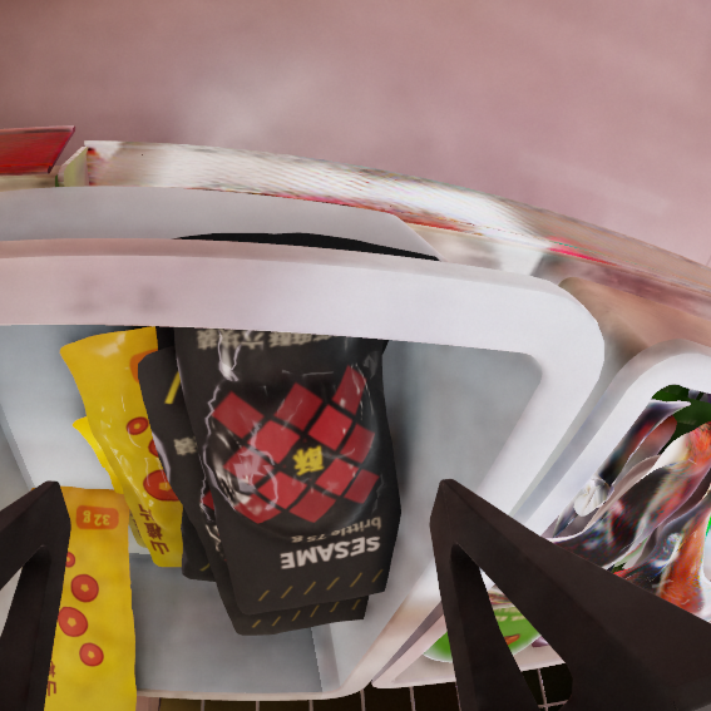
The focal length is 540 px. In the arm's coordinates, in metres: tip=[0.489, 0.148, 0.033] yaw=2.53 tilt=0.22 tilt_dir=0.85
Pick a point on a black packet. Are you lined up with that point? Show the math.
Black packet: at (332, 450)
Spot straight below the gripper: (256, 315)
Gap right in the picture: about 0.029 m
Gap up in the picture: about -0.057 m
Picture right, in the arm's axes = (cos(yaw), sin(yaw)) = (cos(2.53), sin(2.53)) = (-0.819, 0.574)
Picture up, in the arm's axes = (-sin(yaw), cos(yaw)) = (-0.574, -0.819)
Move = gap right * picture right + gap up * picture up = 0.029 * (-0.819, 0.574) + (-0.057) * (-0.574, -0.819) = (0.009, 0.063) m
Goal = tip + move = (0.489, 0.148) + (0.009, 0.063) = (0.498, 0.211) m
Length of the move = sqrt(0.009^2 + 0.063^2) = 0.064 m
Lined up (within 0.02 m)? 0.064 >= 0.02, so no
